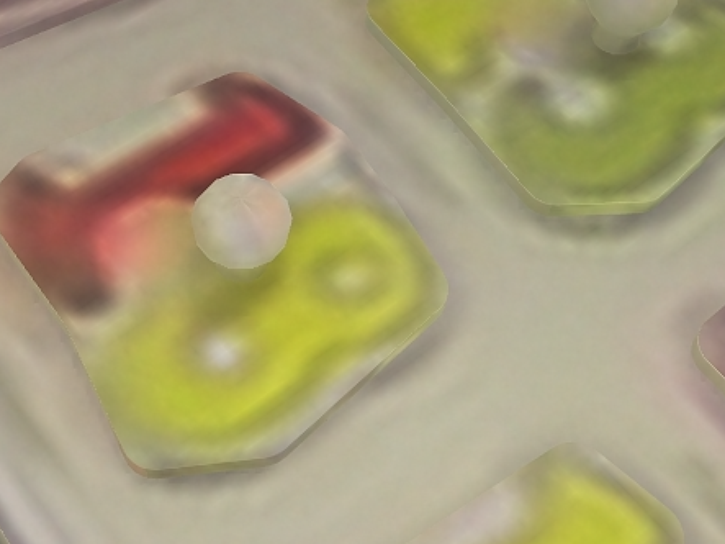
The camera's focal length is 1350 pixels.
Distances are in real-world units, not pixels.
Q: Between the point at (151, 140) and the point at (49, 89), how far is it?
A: 1.6 centimeters
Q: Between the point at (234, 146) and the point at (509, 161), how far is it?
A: 3.1 centimeters
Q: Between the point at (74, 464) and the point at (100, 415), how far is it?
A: 0.6 centimeters
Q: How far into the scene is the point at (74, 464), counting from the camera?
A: 13.4 centimeters
